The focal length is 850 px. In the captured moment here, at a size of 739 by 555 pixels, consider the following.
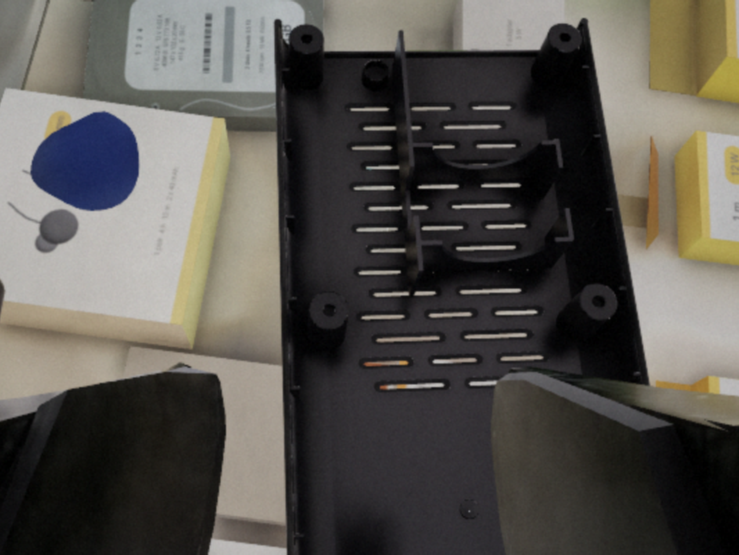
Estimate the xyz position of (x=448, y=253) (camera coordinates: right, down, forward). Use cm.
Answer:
(1.9, -0.6, 20.8)

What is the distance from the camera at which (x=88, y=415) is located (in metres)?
0.061

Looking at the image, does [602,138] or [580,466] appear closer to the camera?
[580,466]

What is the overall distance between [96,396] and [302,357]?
14.4cm

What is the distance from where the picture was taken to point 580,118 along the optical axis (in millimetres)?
231

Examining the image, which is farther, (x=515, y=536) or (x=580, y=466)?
(x=515, y=536)

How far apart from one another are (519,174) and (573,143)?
1.8cm

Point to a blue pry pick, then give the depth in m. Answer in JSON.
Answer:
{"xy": [90, 168], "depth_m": 0.221}

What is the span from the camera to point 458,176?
0.226 m

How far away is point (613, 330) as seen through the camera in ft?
0.693

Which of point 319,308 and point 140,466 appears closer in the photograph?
point 140,466

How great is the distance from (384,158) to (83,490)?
17.6 cm

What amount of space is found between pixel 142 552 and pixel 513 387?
1.64 inches

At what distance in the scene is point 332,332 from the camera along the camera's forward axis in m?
0.194

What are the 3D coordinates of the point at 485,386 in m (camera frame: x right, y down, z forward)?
(0.029, 0.027, 0.210)

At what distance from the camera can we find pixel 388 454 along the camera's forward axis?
7.94 inches

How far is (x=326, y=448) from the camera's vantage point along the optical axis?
0.659 feet

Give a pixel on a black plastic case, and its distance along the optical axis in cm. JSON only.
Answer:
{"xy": [440, 489], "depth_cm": 20.0}

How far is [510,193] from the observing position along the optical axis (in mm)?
228
